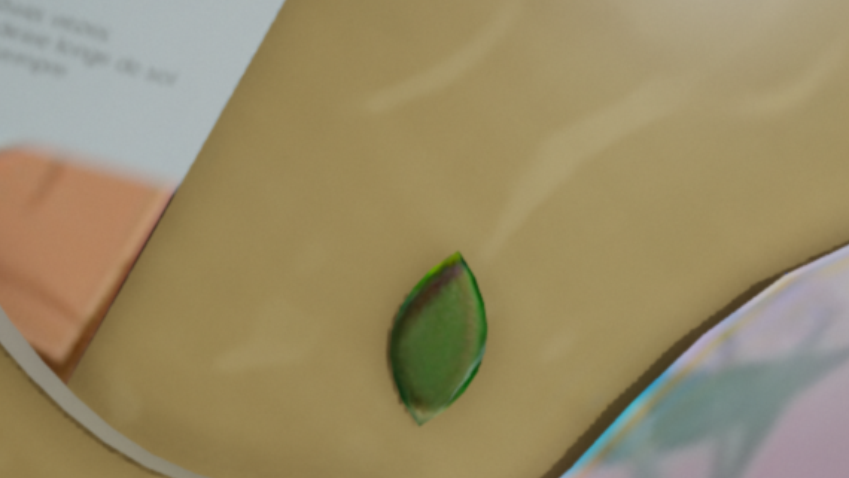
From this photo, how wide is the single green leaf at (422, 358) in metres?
Around 0.020 m, I'd say.

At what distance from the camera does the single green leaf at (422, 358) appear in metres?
The camera is 0.170 m from the single green leaf at (422, 358).

